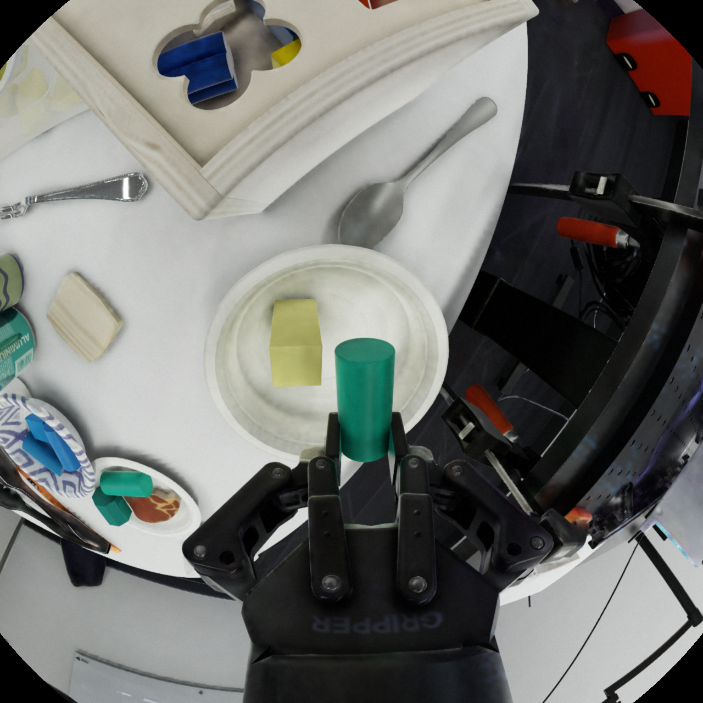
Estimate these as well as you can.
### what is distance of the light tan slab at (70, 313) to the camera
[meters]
~0.183 meters

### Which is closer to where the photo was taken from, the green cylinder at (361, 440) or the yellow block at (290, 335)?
the green cylinder

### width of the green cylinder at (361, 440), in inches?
~1.1 inches

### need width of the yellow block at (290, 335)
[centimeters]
~2.9 centimeters

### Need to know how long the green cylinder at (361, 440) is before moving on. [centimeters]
~6.5 centimeters

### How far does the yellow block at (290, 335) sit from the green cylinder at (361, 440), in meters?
~0.071 meters

